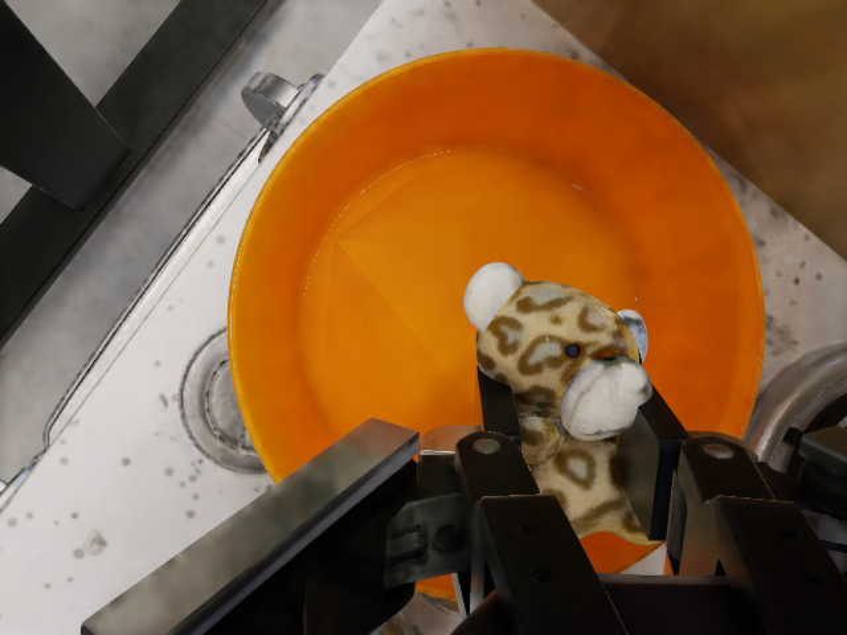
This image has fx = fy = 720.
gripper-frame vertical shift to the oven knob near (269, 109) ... up: 5.8 cm
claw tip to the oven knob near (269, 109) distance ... 19.0 cm
